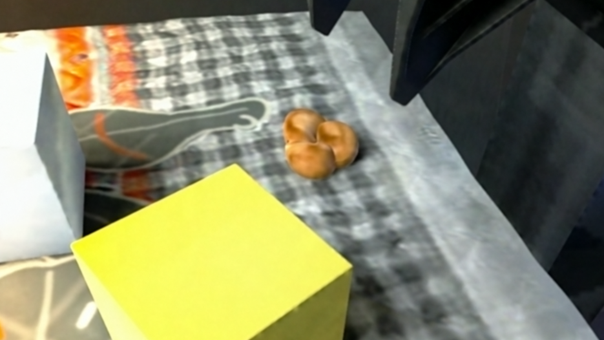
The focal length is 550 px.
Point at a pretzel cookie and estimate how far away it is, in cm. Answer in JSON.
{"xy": [330, 141], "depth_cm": 28.8}
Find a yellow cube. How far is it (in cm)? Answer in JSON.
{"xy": [249, 297], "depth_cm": 16.1}
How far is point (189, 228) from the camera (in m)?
0.175
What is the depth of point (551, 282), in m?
0.254
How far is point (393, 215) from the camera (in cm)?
27.0
